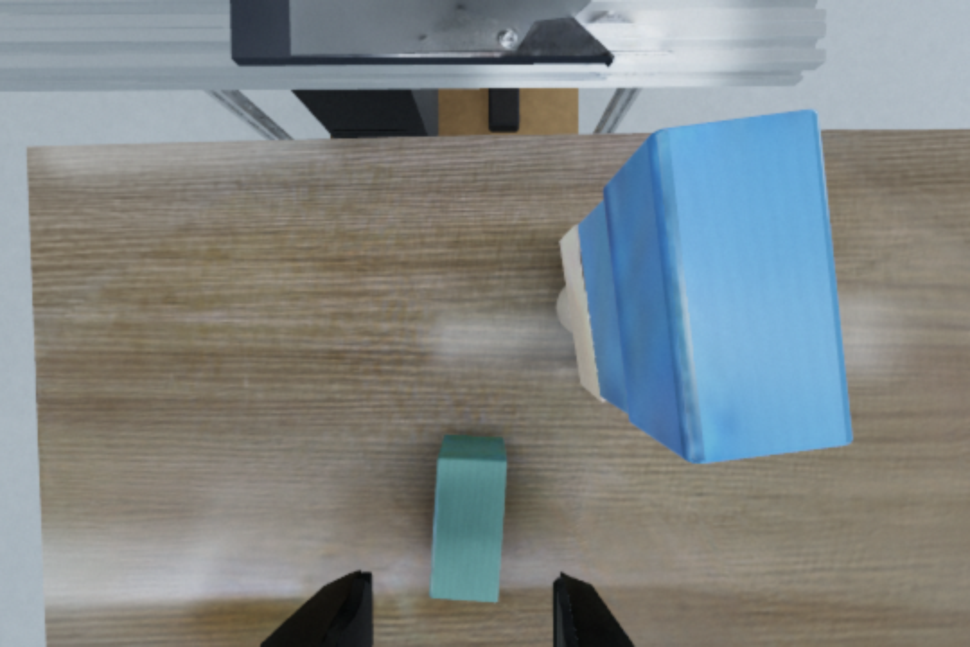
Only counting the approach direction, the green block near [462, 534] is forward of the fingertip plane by 5.1 centimetres.
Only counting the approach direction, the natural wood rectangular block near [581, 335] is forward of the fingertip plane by 3.4 centimetres.
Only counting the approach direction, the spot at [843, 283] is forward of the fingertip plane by 7.8 centimetres.
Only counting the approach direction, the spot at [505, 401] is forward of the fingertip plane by 8.0 centimetres.
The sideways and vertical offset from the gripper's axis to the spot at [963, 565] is 24.9 centimetres right and 4.1 centimetres down.
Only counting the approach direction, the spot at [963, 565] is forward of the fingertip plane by 8.2 centimetres.
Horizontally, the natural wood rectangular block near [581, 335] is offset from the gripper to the right.
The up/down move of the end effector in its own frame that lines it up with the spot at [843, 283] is 10.3 centimetres up.
